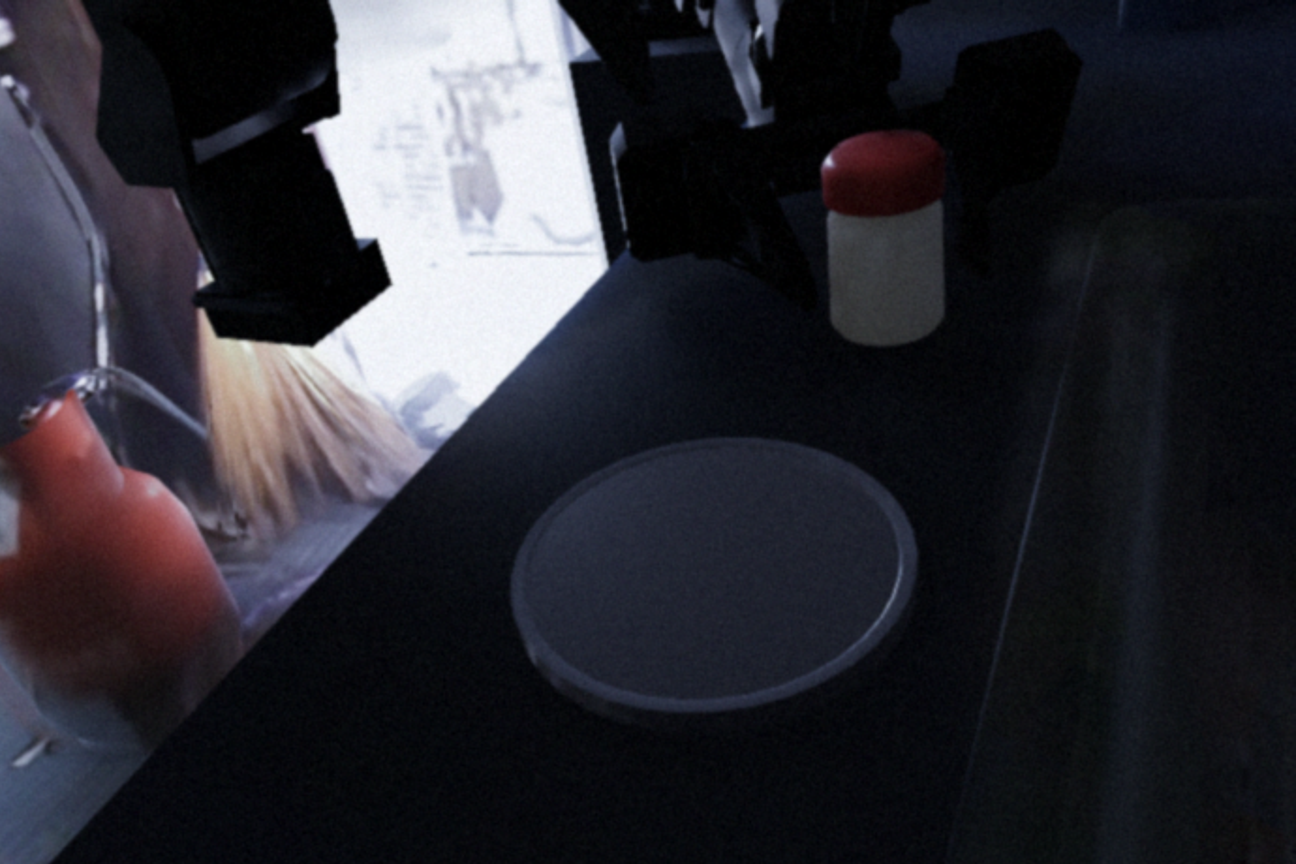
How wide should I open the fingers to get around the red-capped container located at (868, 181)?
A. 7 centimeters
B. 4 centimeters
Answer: B
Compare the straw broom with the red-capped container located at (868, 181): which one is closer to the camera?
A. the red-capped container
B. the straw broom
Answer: A
